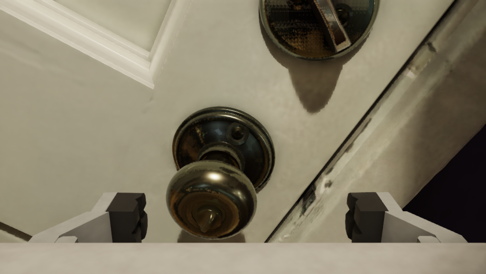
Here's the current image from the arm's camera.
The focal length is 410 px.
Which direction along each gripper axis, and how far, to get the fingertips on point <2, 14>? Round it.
6 inches left / 3 inches up / 5 inches forward
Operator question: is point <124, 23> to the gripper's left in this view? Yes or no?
yes
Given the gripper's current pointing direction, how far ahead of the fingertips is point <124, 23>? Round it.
5 inches
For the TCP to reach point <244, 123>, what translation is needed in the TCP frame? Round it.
0 inches left / 0 inches up / 4 inches forward
